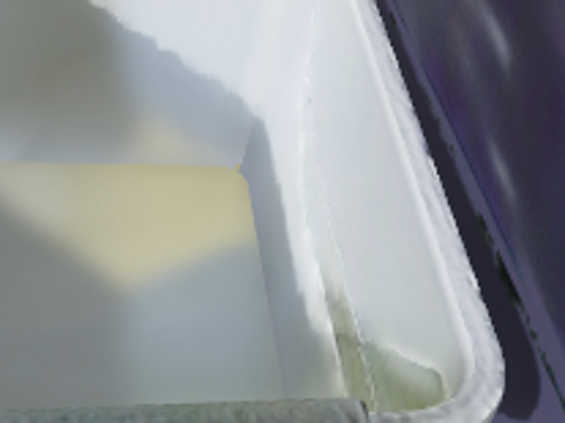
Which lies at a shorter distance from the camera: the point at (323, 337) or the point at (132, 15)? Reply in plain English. Closer: the point at (323, 337)
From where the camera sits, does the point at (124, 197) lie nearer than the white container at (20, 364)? No.
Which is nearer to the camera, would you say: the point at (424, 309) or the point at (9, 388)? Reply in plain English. Pretty sure it's the point at (424, 309).
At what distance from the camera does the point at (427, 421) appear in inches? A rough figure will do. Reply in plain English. Roughly 8 inches.
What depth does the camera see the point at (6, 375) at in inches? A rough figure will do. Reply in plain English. Roughly 13 inches.
